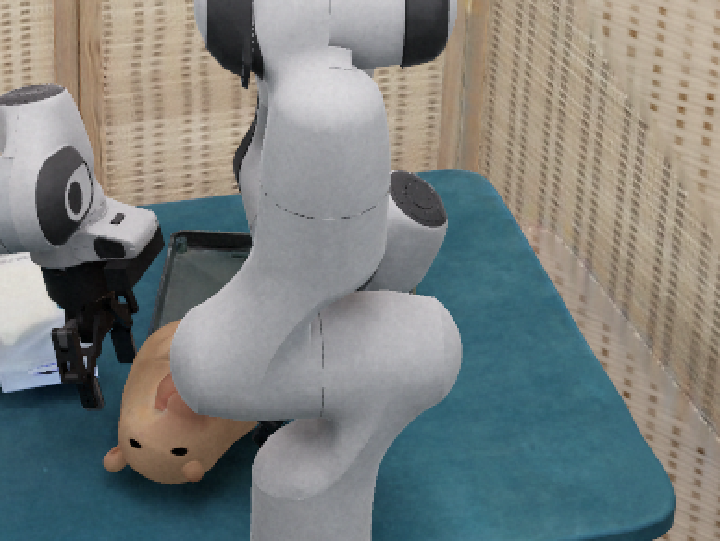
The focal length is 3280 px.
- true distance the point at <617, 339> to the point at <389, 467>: 0.82 meters
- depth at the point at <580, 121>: 3.98 meters
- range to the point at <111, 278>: 3.24 meters
